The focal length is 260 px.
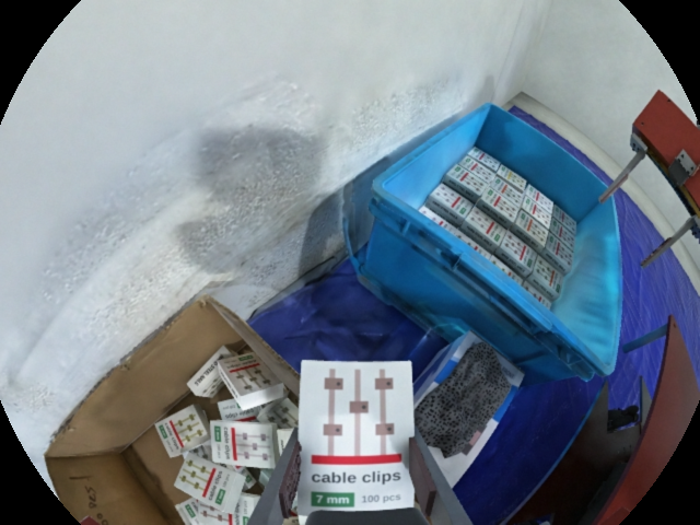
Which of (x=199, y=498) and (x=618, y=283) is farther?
(x=618, y=283)

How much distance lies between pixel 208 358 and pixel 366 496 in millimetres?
335

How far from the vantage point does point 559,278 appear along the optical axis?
470 mm

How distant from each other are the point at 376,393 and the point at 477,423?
0.25 metres

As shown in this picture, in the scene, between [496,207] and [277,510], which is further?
[496,207]

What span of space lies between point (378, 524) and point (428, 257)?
0.33 m

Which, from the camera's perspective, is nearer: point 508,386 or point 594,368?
point 594,368

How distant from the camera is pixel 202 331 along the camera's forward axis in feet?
0.96

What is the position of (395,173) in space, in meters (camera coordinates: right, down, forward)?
(0.061, -0.120, 0.332)

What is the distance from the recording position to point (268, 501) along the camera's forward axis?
64 mm

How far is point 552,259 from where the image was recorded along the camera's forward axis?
1.571ft

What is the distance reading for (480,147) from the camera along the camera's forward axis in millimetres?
647

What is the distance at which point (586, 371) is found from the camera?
0.758 ft

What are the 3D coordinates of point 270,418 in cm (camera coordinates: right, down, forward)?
(-10.8, 21.1, 29.6)

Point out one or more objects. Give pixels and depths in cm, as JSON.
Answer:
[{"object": "dark grey speckled slab", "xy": [448, 410], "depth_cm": 26.9}, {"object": "pack", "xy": [463, 181], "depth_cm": 56.1}, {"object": "small carton", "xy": [259, 378], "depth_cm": 30.5}, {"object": "blue plastic crate", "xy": [405, 271], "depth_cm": 40.1}]

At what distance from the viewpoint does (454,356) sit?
32.2 centimetres

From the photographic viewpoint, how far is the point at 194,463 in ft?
0.77

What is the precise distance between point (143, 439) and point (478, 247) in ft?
2.61
